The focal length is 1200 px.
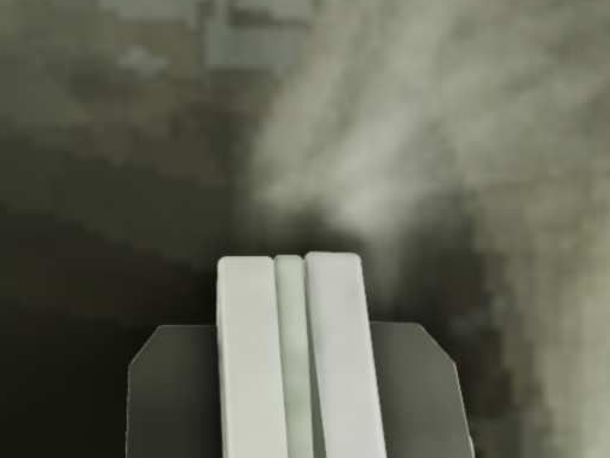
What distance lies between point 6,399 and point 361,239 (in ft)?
0.169

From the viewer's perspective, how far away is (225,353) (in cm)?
8.7

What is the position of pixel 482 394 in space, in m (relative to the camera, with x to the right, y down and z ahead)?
(0.016, 0.015, 0.108)

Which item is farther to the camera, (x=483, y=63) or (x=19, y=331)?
(x=19, y=331)

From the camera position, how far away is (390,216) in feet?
0.315

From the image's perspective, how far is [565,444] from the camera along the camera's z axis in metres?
0.110

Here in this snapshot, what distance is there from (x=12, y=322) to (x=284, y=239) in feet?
0.112

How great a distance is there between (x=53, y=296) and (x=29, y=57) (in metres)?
0.029

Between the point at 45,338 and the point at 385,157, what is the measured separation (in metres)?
0.045

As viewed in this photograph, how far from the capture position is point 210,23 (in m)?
0.087

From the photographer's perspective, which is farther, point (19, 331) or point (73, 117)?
point (19, 331)

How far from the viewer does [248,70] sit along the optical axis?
0.089 metres

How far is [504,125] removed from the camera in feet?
0.286

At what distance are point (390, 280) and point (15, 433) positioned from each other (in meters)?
0.055

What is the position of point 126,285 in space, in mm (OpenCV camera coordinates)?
(-17, 5, 110)

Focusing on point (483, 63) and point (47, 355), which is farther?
point (47, 355)

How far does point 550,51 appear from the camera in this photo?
8.2cm

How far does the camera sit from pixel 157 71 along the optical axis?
3.59 inches

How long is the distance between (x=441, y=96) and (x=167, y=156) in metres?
0.024

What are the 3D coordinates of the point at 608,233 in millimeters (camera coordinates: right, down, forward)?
(22, 0, 92)

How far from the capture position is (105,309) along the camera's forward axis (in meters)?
0.113
